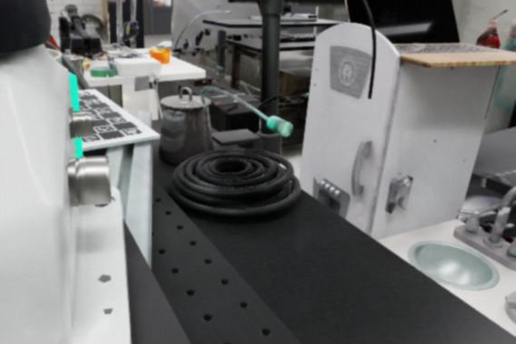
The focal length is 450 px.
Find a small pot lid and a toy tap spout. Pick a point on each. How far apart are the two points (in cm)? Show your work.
Small pot lid: pixel (192, 101), depth ≈ 49.2 cm
Toy tap spout: pixel (496, 233), depth ≈ 92.8 cm
Gap across the image ≈ 63.0 cm
Depth gap = 92.8 - 49.2 = 43.6 cm
Straight-line distance = √(gap across the image² + depth gap²) = √(63.0² + 43.6²) = 76.6 cm
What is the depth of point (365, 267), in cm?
34.6
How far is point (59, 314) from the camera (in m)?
0.161
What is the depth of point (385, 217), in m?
0.962
